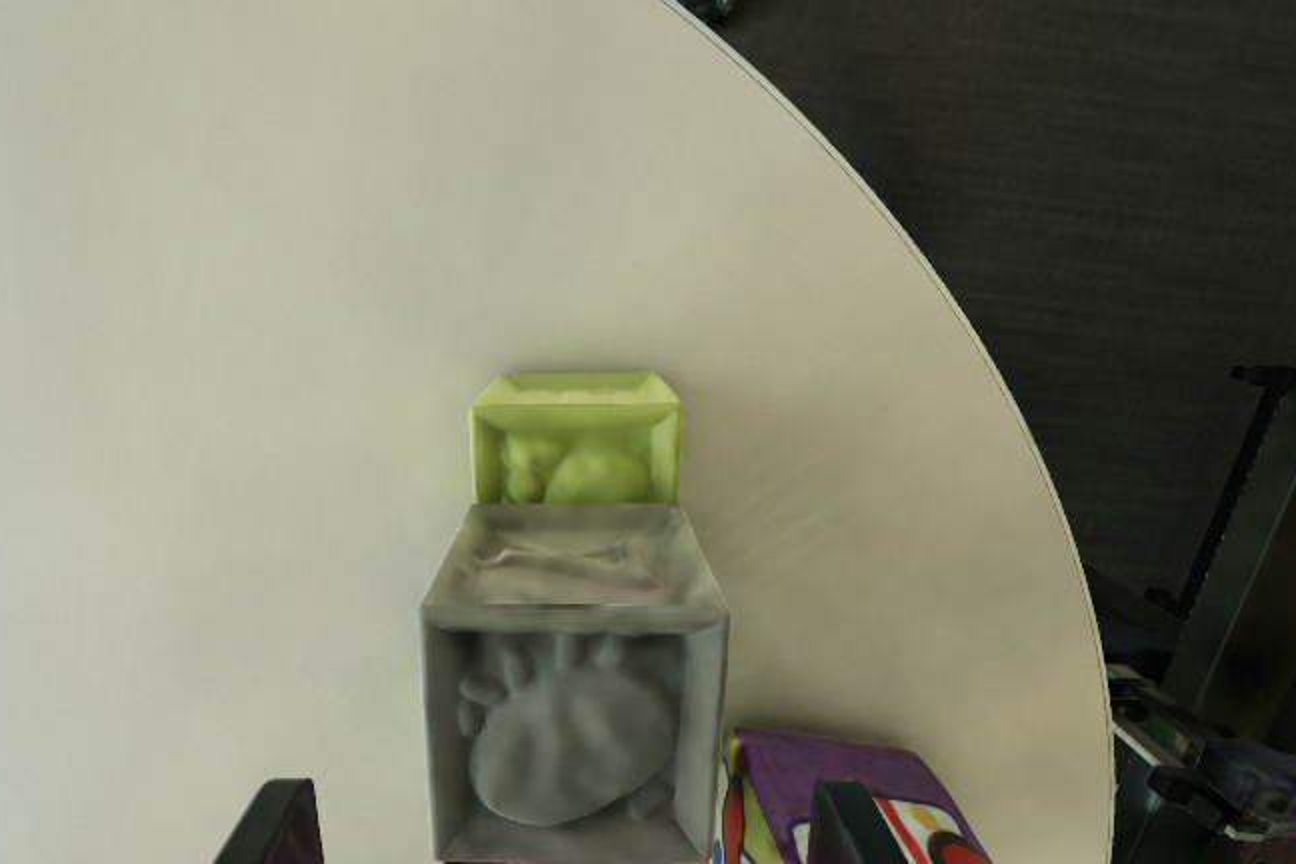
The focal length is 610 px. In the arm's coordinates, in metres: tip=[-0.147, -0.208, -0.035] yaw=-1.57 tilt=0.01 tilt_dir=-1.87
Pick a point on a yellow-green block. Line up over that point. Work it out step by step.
Yellow-green block: pixel (517, 465)
Going straight down, the gripper lands at: (566, 754)
Gap right in the image ≈ -0.014 m
Gap up in the image ≈ 0.037 m
Image right, in the arm's axes = (cos(yaw), sin(yaw)) = (cos(-1.57), sin(-1.57)) = (0.001, -1.000)
Image up, in the arm's axes = (-sin(yaw), cos(yaw)) = (1.000, 0.001)
Move = gap right × image right + gap up × image up = -0.014 × (0.001, -1.000) + 0.037 × (1.000, 0.001) = (0.037, 0.014) m
Target = tip + move = (-0.147, -0.208) + (0.037, 0.014) = (-0.110, -0.194) m
Distance to move = √(0.037² + 0.014²) = 0.040 m
Lined up to begin with (within 0.02 m)? 0.040 ≥ 0.02, so no
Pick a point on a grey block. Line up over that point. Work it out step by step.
Grey block: pixel (521, 729)
Going straight down, the gripper lands at: (566, 754)
Gap right in the image ≈ -0.008 m
Gap up in the image ≈ 0.004 m
Image right, in the arm's axes = (cos(yaw), sin(yaw)) = (cos(-1.57), sin(-1.57)) = (0.001, -1.000)
Image up, in the arm's axes = (-sin(yaw), cos(yaw)) = (1.000, 0.001)
Move = gap right × image right + gap up × image up = -0.008 × (0.001, -1.000) + 0.004 × (1.000, 0.001) = (0.004, 0.008) m
Target = tip + move = (-0.147, -0.208) + (0.004, 0.008) = (-0.143, -0.200) m
Distance to move = √(0.004² + 0.008²) = 0.009 m
Lined up to begin with (within 0.02 m)? 0.009 < 0.02, so yes
